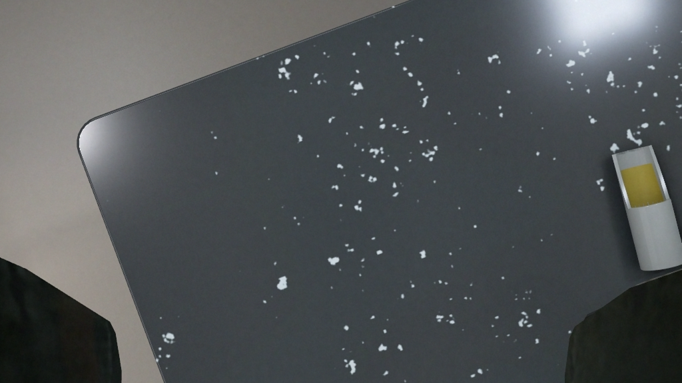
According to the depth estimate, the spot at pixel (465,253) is 0.385 meters from the camera.
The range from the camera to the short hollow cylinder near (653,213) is 0.365 meters.
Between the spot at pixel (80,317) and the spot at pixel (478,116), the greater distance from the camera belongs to the spot at pixel (478,116).
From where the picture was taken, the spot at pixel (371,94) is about 0.385 meters away.
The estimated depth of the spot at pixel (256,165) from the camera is 0.385 meters.
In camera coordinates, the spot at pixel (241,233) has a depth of 0.385 meters.
